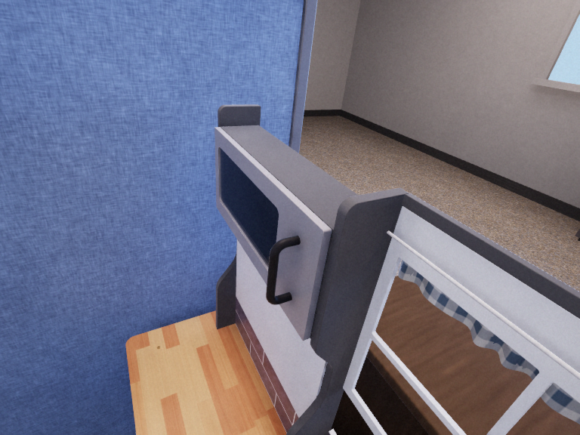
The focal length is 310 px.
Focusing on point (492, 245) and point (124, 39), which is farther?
point (124, 39)

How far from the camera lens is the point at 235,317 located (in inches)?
30.40

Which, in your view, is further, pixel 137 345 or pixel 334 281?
pixel 137 345

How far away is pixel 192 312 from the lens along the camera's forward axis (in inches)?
32.31

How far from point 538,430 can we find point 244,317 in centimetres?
54.5

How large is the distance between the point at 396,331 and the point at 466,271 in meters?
0.43

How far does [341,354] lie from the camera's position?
0.39m

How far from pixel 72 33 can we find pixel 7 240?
0.36 metres

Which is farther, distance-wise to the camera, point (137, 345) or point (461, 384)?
point (137, 345)

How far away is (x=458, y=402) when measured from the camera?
515mm

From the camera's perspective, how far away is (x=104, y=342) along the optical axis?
28.89 inches

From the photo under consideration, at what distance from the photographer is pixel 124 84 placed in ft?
1.64

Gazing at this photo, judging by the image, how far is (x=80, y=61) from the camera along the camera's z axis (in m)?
0.46

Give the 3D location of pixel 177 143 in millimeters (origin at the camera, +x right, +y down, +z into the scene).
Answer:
(-210, -139, 586)

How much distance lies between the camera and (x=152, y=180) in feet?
1.96

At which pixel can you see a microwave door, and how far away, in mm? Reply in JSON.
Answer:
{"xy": [285, 256], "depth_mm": 357}

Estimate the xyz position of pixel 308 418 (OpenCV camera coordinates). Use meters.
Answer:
(0.026, 0.284, 0.443)

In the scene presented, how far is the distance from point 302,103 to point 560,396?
23.61 inches
